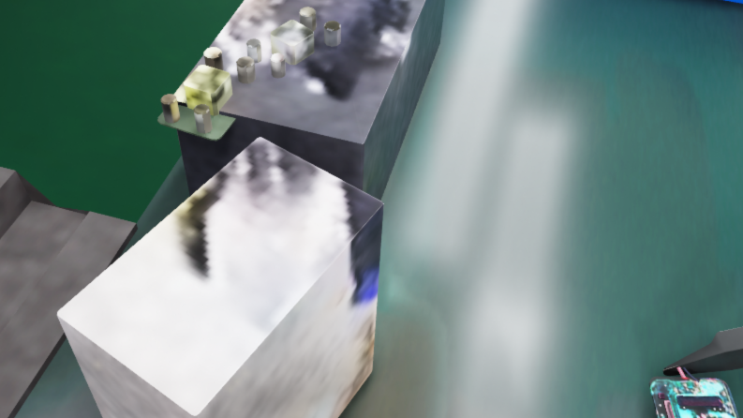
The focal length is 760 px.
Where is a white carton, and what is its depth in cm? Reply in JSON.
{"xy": [184, 303], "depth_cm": 29.5}
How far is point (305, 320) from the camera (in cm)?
31.4
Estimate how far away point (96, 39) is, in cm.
180.3
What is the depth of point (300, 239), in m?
0.320
